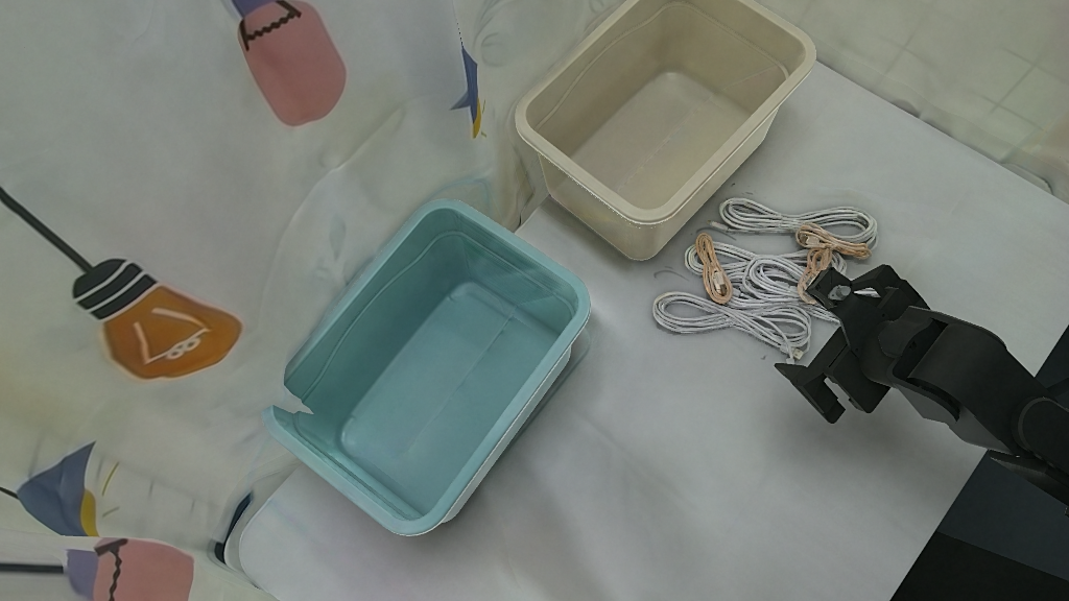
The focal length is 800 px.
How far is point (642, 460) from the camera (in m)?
0.919
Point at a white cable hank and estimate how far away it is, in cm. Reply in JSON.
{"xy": [729, 304], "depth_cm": 96.8}
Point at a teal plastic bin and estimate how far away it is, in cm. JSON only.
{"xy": [456, 344], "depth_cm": 98.1}
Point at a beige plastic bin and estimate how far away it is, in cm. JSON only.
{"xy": [636, 92], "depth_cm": 109.1}
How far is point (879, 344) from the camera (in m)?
0.695
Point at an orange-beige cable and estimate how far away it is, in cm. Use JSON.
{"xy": [824, 237], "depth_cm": 97.8}
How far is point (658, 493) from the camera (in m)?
0.905
